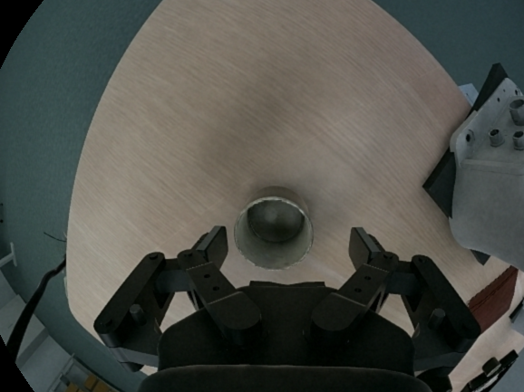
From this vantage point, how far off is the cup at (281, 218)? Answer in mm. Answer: Measured from the camera, the cup at (281, 218) is 188 mm away.
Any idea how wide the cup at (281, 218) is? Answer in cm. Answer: The cup at (281, 218) is approximately 5.5 cm in width.
